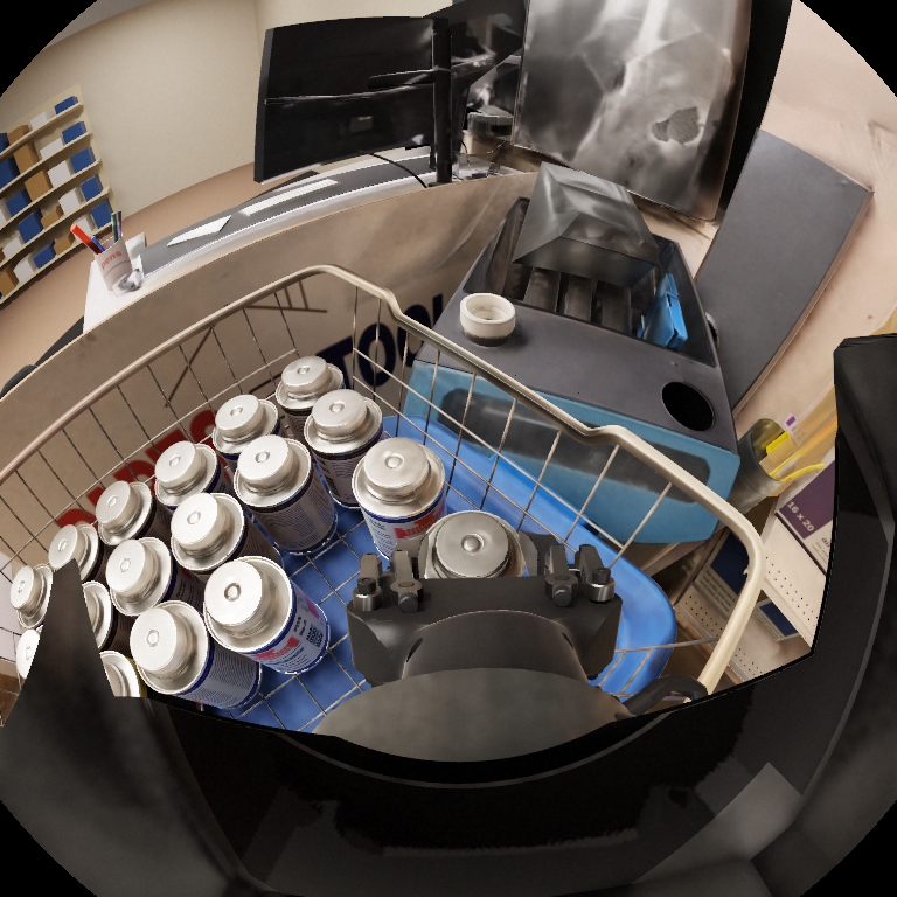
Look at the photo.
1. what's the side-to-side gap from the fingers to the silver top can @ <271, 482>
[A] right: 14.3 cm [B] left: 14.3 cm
[B]
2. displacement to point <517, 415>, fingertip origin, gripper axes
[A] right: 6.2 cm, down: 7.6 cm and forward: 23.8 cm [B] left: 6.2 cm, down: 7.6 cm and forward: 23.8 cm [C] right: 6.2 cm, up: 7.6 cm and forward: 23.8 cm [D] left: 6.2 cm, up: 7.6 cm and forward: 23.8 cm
[C]
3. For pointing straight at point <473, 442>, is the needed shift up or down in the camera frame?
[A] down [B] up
[B]
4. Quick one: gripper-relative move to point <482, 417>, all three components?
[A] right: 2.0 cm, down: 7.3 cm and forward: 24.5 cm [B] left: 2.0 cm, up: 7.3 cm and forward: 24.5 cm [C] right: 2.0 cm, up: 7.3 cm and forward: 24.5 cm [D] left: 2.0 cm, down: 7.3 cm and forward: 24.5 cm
[C]
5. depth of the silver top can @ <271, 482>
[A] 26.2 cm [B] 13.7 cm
[A]
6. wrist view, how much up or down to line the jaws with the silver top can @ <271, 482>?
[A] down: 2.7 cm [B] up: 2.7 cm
[B]
